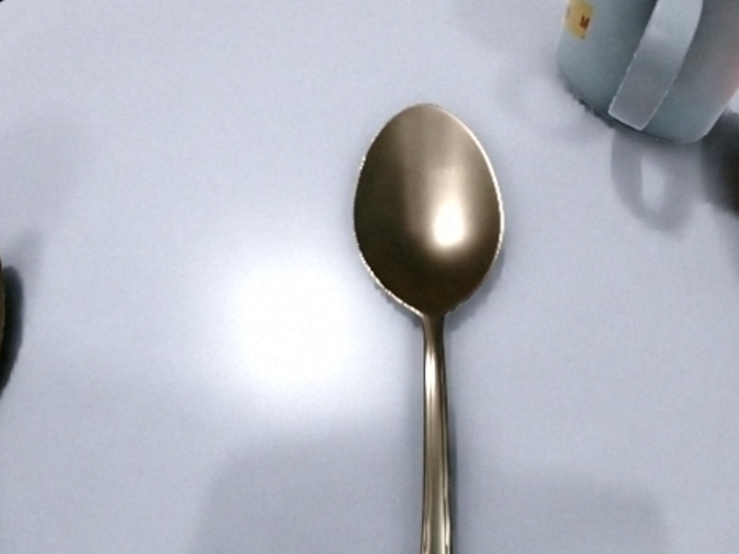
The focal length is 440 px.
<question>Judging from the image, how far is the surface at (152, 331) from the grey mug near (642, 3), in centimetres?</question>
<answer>19.1 centimeters</answer>
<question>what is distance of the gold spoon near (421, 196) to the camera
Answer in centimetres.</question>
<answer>13.5 centimeters</answer>
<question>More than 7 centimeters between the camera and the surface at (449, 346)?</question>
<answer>Yes</answer>
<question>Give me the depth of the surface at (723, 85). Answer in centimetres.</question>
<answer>11.3 centimeters</answer>
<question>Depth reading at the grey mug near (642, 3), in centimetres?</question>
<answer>10.6 centimeters</answer>
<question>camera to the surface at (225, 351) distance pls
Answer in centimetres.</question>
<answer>11.9 centimeters</answer>
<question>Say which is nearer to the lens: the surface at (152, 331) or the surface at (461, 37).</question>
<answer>The surface at (152, 331)</answer>
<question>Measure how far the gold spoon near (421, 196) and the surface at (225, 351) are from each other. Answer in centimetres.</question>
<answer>7.5 centimeters</answer>
